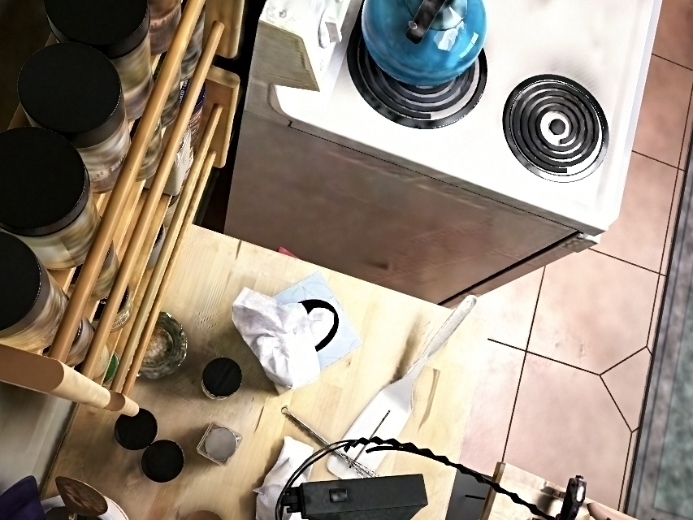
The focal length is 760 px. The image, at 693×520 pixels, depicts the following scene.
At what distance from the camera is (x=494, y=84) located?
1.254 metres

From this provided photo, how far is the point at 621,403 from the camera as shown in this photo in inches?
85.55

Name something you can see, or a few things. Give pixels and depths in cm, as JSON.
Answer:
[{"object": "spatula", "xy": [399, 409], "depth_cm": 110.2}, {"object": "wooden spice shelf", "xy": [30, 370], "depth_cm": 35.3}, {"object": "white tissue", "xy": [292, 337], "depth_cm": 95.7}, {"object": "blue kettle", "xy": [409, 49], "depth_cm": 112.9}]

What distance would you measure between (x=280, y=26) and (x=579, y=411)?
5.209ft

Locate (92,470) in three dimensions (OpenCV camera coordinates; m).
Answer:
(-0.332, 0.275, 1.009)

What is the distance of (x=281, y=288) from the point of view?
111.2 centimetres

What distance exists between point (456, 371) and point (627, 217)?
1.402 m

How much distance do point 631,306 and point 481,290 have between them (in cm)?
72.3

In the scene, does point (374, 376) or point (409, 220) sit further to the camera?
point (409, 220)

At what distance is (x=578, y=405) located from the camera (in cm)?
214.6

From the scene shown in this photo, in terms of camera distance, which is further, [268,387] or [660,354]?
[660,354]

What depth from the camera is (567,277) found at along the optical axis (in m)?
2.229

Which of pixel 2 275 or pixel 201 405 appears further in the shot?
pixel 201 405

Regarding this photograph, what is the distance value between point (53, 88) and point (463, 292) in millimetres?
1542

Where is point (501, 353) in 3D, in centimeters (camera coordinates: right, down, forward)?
(43.7, 26.2, 213.6)

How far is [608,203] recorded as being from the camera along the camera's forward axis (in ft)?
4.069

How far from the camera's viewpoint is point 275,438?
1.063 meters

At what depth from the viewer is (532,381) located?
2.135m
